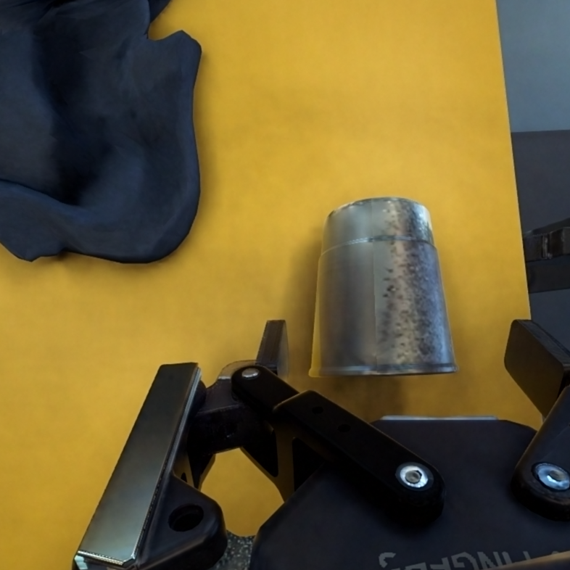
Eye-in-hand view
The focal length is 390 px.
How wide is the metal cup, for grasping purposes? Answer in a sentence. Edge to edge, the metal cup spans 2.1 inches.
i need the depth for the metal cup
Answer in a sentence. From the lens, the metal cup is about 5.9 inches away.
